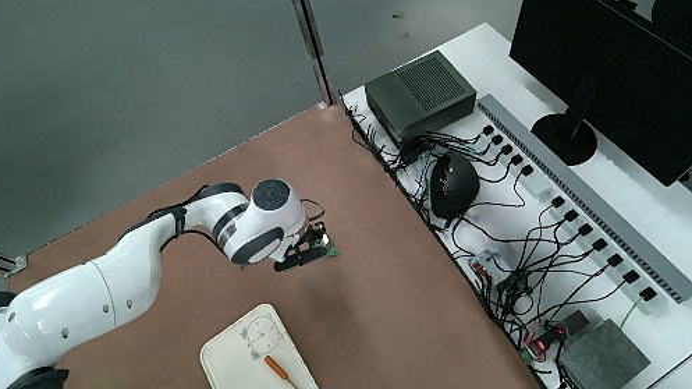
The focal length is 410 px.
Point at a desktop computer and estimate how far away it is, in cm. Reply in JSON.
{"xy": [435, 88], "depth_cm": 136.1}
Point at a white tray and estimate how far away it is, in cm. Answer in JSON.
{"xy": [236, 361], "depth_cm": 107.2}
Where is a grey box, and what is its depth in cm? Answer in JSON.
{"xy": [614, 364], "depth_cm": 92.9}
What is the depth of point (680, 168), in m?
1.00
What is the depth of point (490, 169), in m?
1.30
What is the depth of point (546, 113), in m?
1.39
